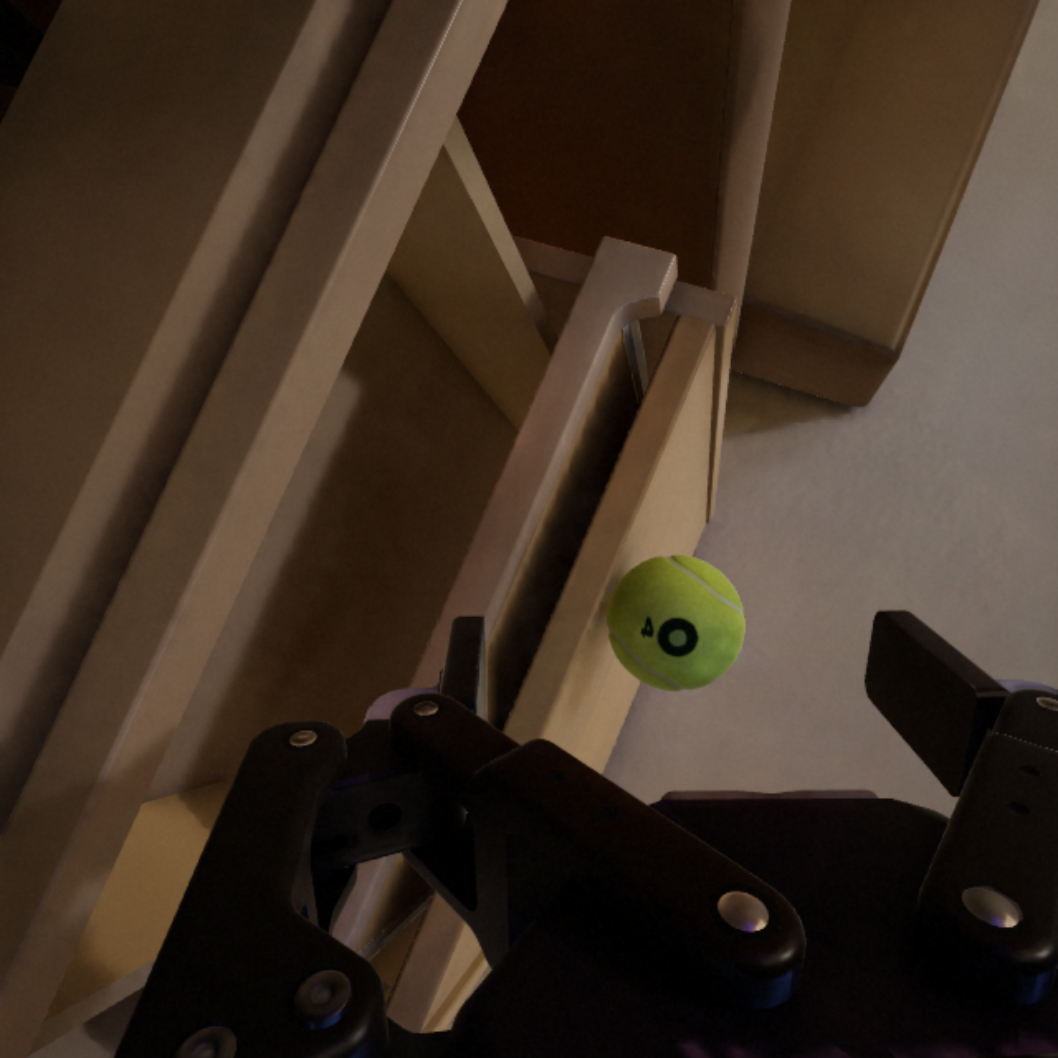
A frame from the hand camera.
With the gripper opened to 3.7 cm, will the yellow green ball near (x=693, y=620) fit between the fingers?
=> no
From where this photo was taken, how far away is the yellow green ball near (x=693, y=620)? Roughly is fine.
=> 31 cm
